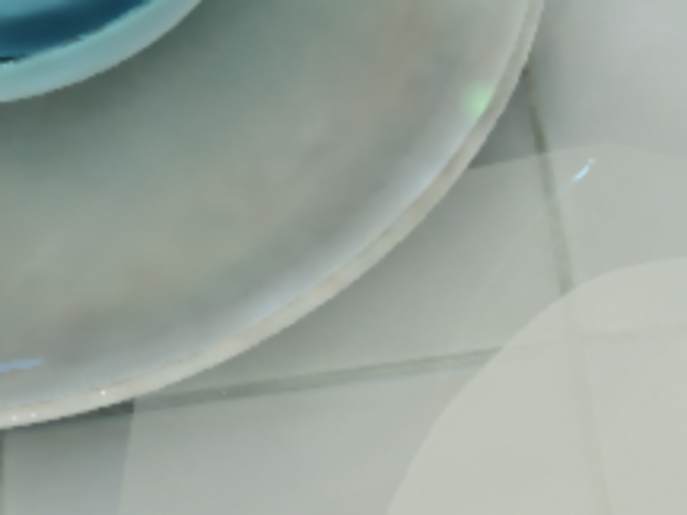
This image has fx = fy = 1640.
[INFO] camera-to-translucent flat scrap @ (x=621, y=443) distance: 30 cm
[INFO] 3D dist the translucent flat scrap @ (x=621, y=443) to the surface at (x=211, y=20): 13 cm
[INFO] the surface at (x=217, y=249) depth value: 33 cm
